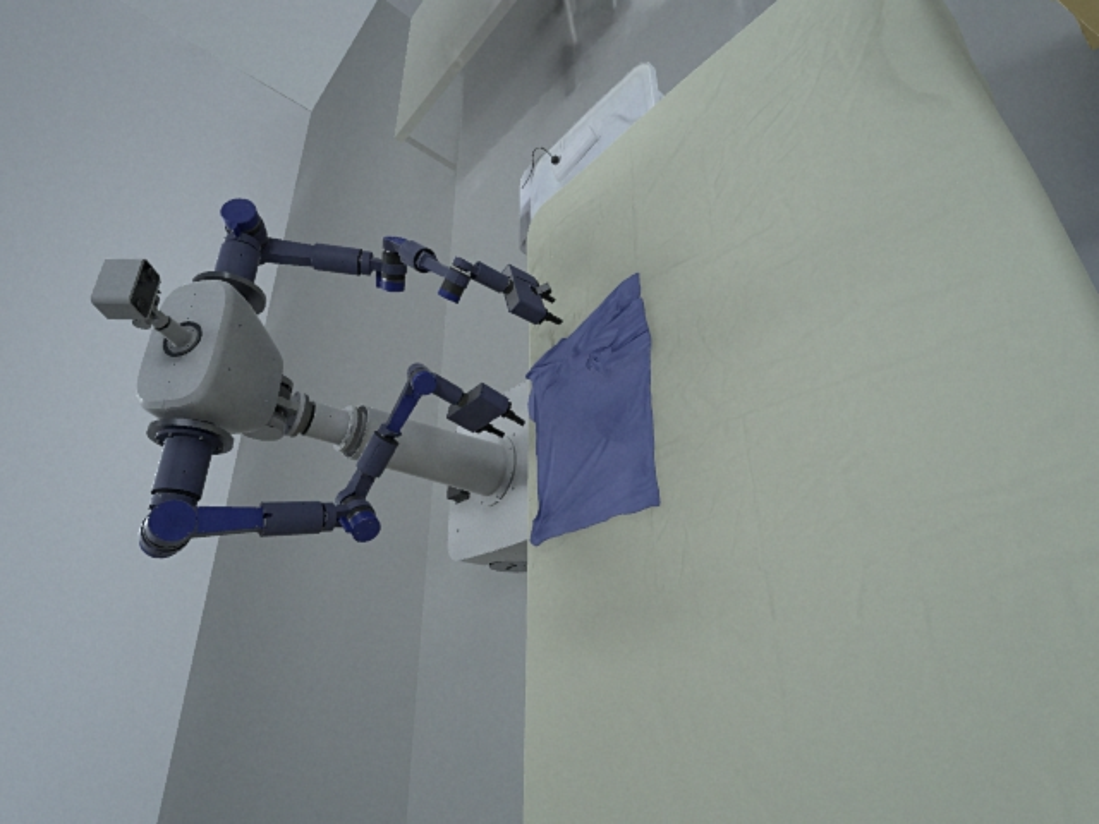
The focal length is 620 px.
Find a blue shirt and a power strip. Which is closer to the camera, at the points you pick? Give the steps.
Blue shirt: pixel (588, 483), depth ≈ 147.1 cm
Power strip: pixel (562, 172), depth ≈ 223.2 cm
Depths: 147.1 < 223.2
Closer to the camera: blue shirt
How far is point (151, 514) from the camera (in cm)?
117.9
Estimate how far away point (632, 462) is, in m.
1.379
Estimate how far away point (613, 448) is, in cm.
143.9
